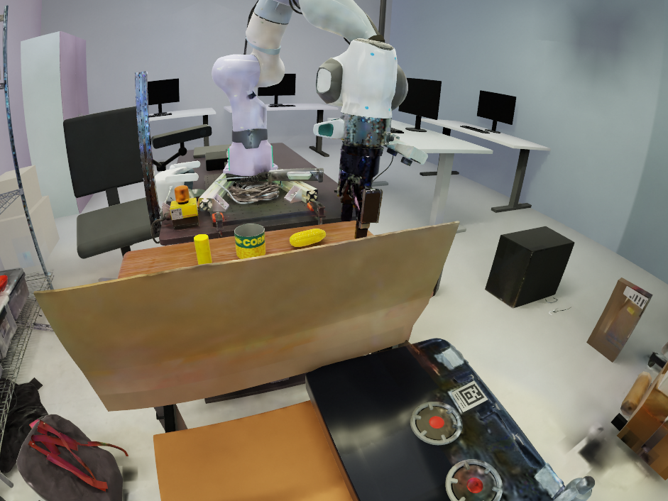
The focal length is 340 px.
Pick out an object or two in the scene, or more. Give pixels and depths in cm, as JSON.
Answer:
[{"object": "grey bag", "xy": [53, 460], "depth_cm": 61.0}, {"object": "dark grey pole", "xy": [381, 29], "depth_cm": 95.3}, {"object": "yellow emergency stop box", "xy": [189, 218], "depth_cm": 83.0}, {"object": "brown cardboard sheet", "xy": [152, 328], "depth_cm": 38.9}, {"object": "yellow corn toy", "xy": [311, 235], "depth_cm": 75.6}]

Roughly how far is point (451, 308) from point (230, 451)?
1.579m

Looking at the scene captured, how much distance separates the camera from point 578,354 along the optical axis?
144.0cm

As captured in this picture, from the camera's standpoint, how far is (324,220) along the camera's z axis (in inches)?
36.35

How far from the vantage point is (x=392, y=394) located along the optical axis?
531mm

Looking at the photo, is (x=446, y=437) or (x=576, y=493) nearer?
(x=576, y=493)

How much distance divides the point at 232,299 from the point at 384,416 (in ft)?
0.970

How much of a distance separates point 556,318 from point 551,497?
170.6 cm

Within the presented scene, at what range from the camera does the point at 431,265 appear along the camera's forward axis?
553mm

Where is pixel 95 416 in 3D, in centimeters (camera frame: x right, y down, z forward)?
(-95.9, 66.7, 103.5)

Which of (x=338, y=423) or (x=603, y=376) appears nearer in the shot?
(x=338, y=423)

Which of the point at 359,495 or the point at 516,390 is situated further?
the point at 516,390

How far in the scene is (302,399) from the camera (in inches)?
49.73

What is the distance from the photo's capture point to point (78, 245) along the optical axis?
120.4 cm

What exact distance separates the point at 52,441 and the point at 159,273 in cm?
89.3

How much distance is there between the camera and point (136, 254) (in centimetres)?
69.3

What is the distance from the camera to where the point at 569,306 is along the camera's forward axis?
1.818 metres

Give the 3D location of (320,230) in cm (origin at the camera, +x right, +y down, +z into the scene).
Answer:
(-3.1, -4.4, 77.5)
